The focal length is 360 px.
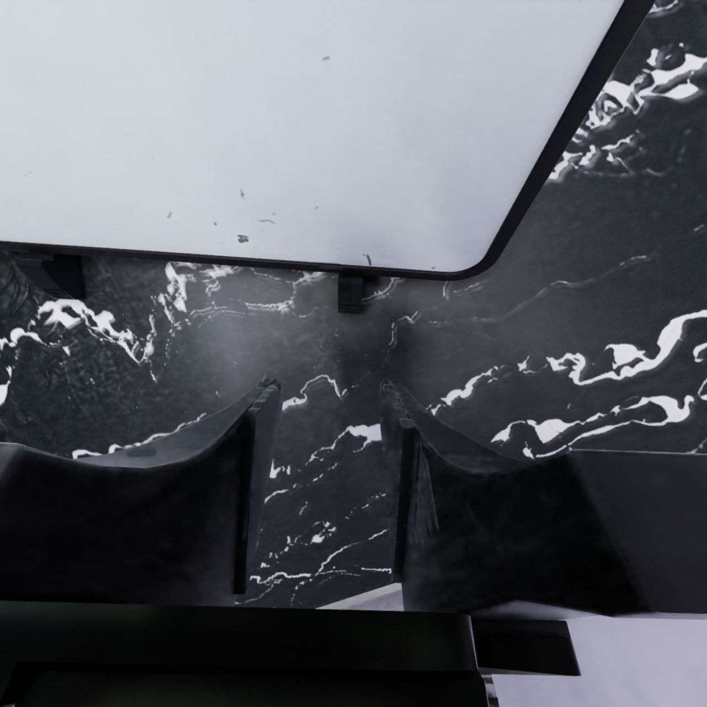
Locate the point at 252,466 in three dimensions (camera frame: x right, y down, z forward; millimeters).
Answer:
(-29, 32, 103)

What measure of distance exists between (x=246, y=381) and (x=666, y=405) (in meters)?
0.26

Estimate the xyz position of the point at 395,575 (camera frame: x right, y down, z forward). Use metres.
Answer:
(0.013, 0.068, 0.110)

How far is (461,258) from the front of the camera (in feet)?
0.55

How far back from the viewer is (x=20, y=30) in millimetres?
96

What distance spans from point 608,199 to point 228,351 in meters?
0.23

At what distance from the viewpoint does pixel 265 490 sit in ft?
0.41

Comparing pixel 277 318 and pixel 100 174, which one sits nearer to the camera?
pixel 100 174

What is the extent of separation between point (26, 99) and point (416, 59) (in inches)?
4.72

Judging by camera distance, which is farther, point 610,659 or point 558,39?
point 610,659

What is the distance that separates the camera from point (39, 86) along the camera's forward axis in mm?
109

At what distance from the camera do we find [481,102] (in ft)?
0.34

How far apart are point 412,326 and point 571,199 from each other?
11.1 cm

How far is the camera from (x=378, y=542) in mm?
246

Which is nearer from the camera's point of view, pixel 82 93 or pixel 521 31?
pixel 521 31

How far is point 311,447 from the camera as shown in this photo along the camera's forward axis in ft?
0.76

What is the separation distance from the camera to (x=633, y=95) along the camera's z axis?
0.619 feet

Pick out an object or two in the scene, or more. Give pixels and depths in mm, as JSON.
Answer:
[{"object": "stand", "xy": [68, 283], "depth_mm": 198}]
